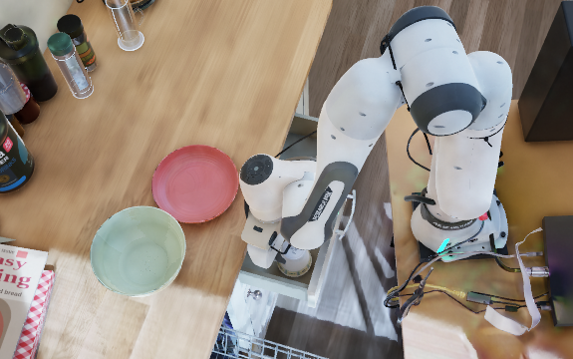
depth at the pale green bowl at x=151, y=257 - 1.5 m
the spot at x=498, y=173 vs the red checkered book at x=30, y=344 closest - the red checkered book at x=30, y=344
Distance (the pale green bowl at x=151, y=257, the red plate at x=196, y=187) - 0.2 m
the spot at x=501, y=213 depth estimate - 1.7 m
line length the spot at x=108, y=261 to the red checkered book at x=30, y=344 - 0.2 m
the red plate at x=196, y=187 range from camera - 1.6 m
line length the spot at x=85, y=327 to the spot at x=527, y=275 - 1.0 m
